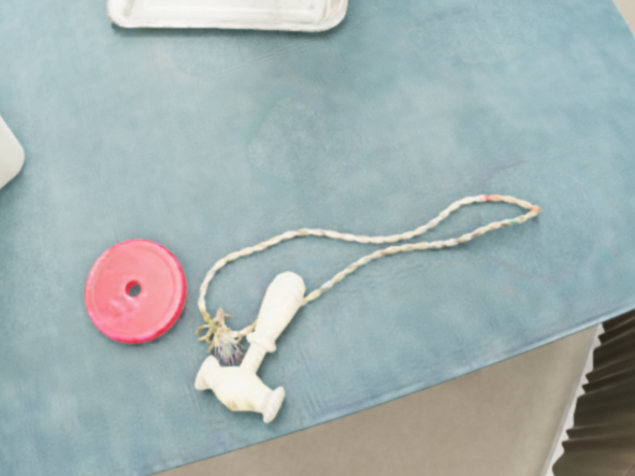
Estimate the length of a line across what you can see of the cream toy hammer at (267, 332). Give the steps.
Real size ~ 12.5 cm
Edges: (229, 408), (296, 275)
Size in pixels = sqrt((296 - 229)**2 + (408 - 275)**2) = 149 px
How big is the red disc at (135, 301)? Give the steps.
Real size ~ 9.6 cm
Edges: (135, 239), (135, 343)
Size in pixels = 343 - 239 = 104 px
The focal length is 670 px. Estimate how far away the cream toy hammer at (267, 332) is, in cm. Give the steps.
Distance = focal length * real size / size in pixels = 670 * 12.5 / 149 = 56.2 cm
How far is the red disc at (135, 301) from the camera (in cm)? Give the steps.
Distance = focal length * real size / size in pixels = 670 * 9.6 / 104 = 61.8 cm
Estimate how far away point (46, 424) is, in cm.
57.3
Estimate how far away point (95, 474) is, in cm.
55.8
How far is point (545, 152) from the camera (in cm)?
62.0
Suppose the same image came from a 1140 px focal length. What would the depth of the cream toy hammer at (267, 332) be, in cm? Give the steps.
Distance = focal length * real size / size in pixels = 1140 * 12.5 / 149 = 95.6 cm
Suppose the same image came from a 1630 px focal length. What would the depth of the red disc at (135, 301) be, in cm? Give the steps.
Distance = focal length * real size / size in pixels = 1630 * 9.6 / 104 = 150.5 cm
